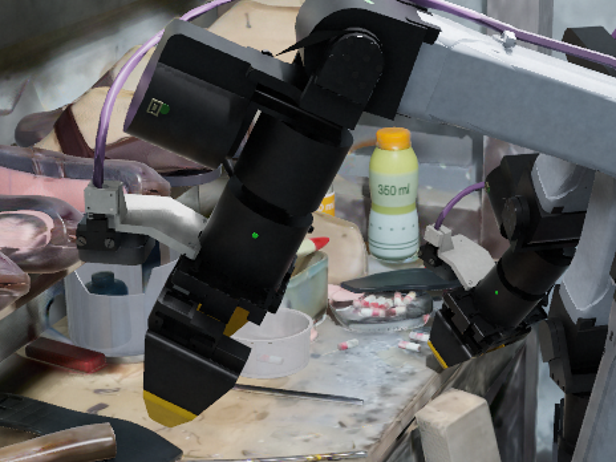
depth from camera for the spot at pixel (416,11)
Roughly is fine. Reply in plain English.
I'd say 111 centimeters.
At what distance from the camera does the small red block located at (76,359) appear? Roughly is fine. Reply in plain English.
Maybe 193 centimeters.
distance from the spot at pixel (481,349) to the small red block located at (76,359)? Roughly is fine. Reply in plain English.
Close to 42 centimeters.
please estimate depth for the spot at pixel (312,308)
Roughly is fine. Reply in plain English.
201 centimeters, roughly.
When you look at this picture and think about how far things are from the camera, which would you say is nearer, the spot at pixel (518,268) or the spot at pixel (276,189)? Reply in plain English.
Looks like the spot at pixel (276,189).
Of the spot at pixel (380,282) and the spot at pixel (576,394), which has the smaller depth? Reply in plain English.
The spot at pixel (576,394) is in front.
